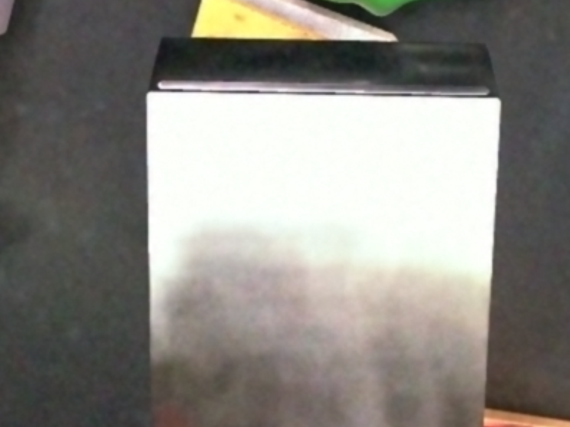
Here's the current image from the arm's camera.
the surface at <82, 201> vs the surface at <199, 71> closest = the surface at <199, 71>
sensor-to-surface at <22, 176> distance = 23.6 cm
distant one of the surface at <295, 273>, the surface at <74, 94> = the surface at <74, 94>
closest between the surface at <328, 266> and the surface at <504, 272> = the surface at <328, 266>
